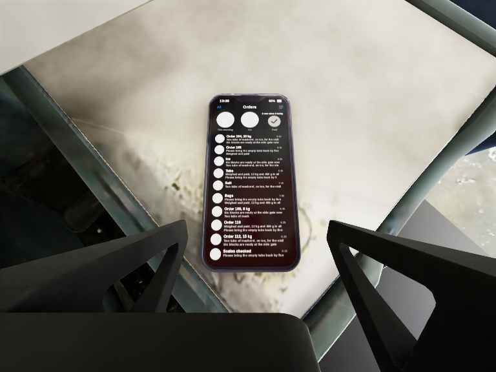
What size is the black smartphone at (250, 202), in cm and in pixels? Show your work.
Real size ≈ 14.8 cm
Opposite edges: (250, 93), (250, 272)
Apparent size = 272 - 93 = 179 px
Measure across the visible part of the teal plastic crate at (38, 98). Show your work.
Real size ≈ 2.2 cm
Opposite edges: (67, 160), (88, 143)
Apparent size = √((88 - 67)² + (160 - 143)²) = 27 px
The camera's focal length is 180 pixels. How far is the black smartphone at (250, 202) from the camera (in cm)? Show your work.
Depth = focal length × real size / apparent size = 180 × 14.8 / 179 = 14.9 cm
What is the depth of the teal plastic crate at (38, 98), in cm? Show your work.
Depth = focal length × real size / apparent size = 180 × 2.2 / 27 = 14.7 cm
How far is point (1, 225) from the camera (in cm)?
35.4
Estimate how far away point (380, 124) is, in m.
0.167
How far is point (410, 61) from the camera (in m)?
0.185
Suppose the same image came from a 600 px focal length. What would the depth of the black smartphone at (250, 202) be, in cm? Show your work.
Depth = focal length × real size / apparent size = 600 × 14.8 / 179 = 49.6 cm
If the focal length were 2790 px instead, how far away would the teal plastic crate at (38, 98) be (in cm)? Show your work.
Depth = focal length × real size / apparent size = 2790 × 2.2 / 27 = 227.3 cm
